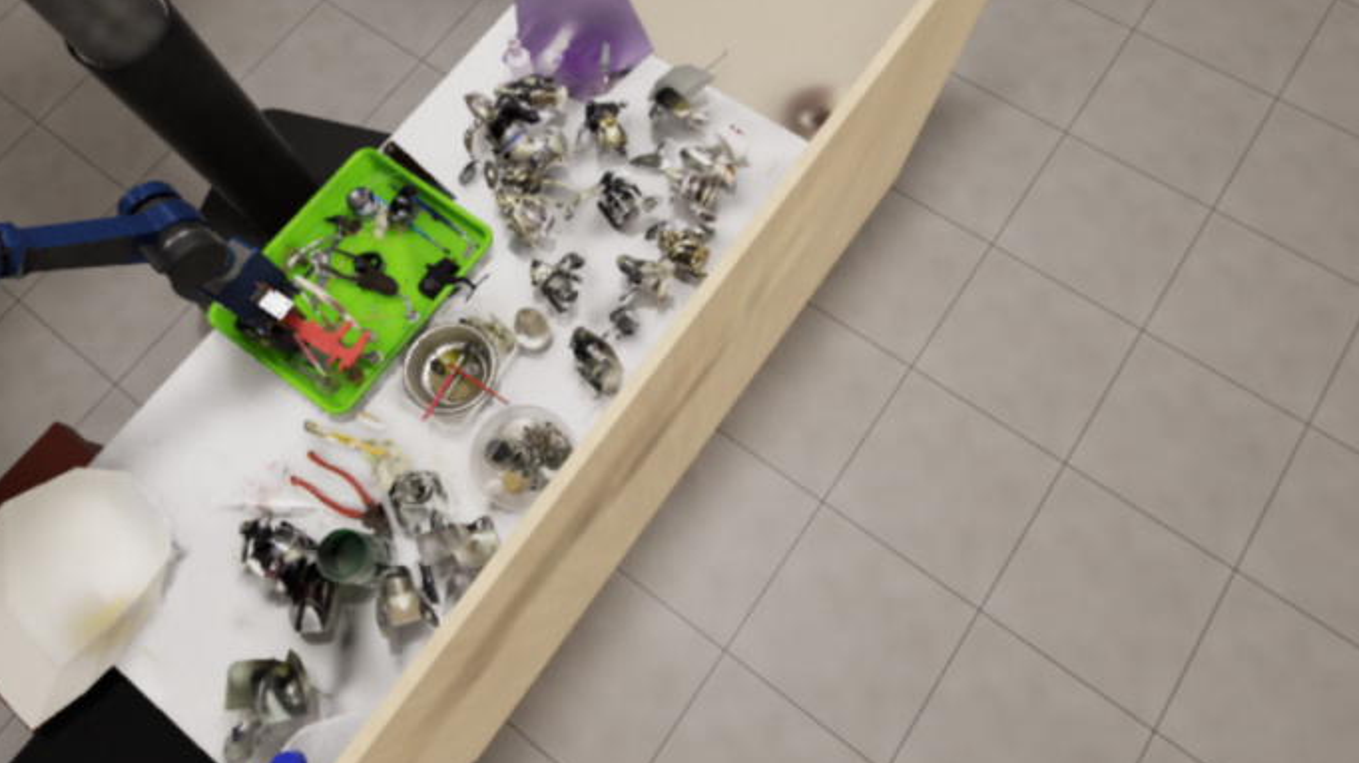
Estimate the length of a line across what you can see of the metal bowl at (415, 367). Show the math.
Real size: about 13.9 cm
Opposite edges: (402, 377), (492, 346)
Apparent size = sqrt((492 - 402)^2 + (377 - 346)^2) = 95 px
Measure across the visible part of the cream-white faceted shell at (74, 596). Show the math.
Real size: about 27.3 cm
Opposite edges: (2, 505), (121, 655)
Apparent size = sqrt((121 - 2)^2 + (655 - 505)^2) = 191 px
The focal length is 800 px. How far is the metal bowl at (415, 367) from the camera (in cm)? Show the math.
Depth = focal length * real size / apparent size = 800 * 13.9 / 95 = 117.1 cm
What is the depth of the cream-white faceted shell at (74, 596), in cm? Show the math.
Depth = focal length * real size / apparent size = 800 * 27.3 / 191 = 114.3 cm
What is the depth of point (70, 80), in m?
2.364
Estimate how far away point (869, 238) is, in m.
2.055
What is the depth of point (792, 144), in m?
1.312
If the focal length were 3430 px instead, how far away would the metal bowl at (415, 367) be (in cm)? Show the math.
Depth = focal length * real size / apparent size = 3430 * 13.9 / 95 = 501.9 cm
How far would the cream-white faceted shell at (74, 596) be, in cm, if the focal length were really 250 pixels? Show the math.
Depth = focal length * real size / apparent size = 250 * 27.3 / 191 = 35.7 cm
